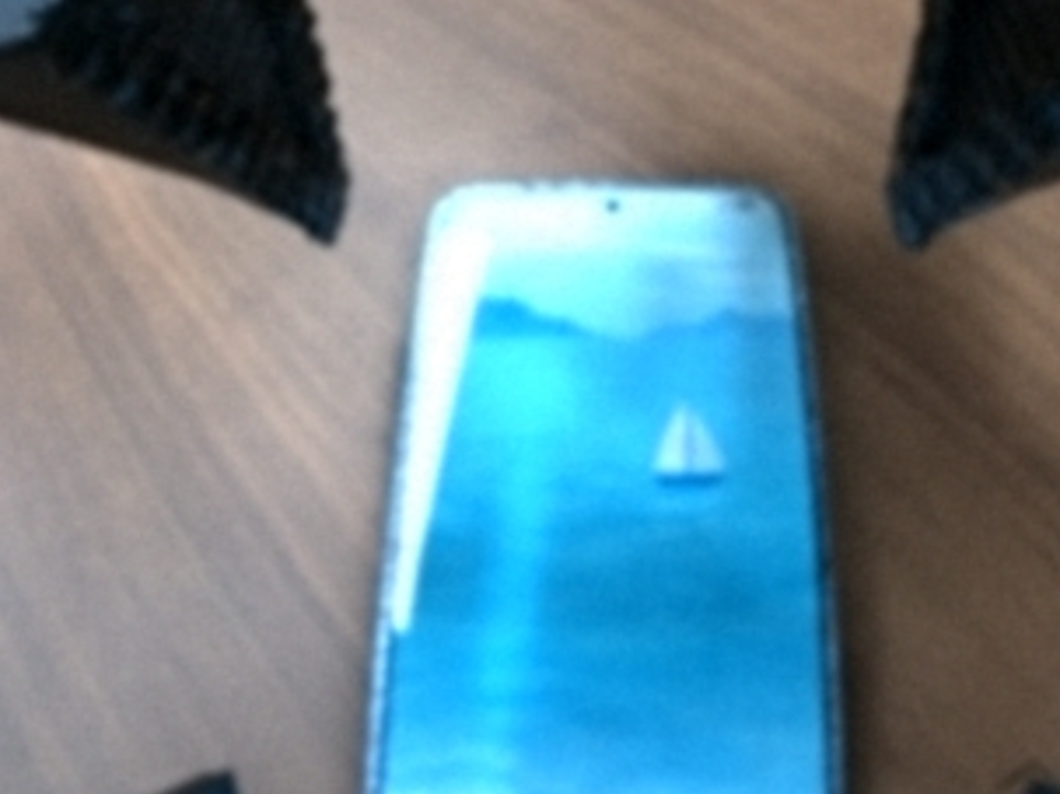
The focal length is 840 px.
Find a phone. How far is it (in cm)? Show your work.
Position in the image: (526, 610)
Opposite edges: (385, 601), (832, 601)
Apparent span = 832 - 385 = 447 px
True span: about 7.0 cm
Distance from the camera = focal length * true span / apparent span = 840 * 7.0 / 447 = 13.2 cm
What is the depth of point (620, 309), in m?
0.15
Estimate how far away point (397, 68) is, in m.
0.19
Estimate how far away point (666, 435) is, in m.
0.14
